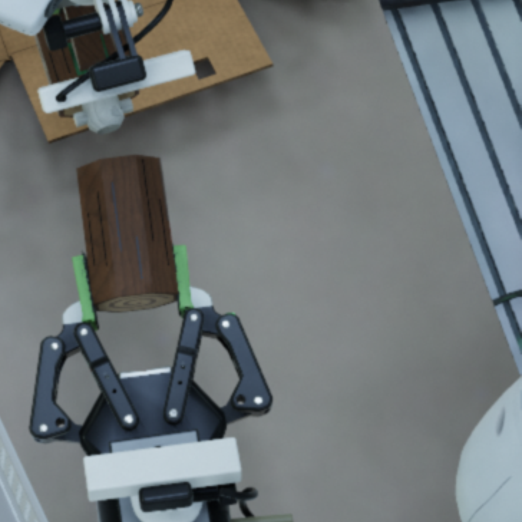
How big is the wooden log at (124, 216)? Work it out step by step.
Physical size: about 9.3 cm
Edge pixels: (117, 156), (137, 311)
Apparent size = sqrt((137 - 117)^2 + (311 - 156)^2) = 156 px
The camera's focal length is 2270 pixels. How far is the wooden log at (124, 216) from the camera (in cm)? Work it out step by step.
Distance from the camera = focal length * physical size / apparent size = 2270 * 9.3 / 156 = 135.3 cm
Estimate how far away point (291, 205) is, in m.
1.547
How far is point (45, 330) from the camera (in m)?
1.528
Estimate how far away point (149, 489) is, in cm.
118.5
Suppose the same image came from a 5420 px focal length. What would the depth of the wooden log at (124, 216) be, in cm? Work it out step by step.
Distance from the camera = focal length * physical size / apparent size = 5420 * 9.3 / 156 = 323.1 cm
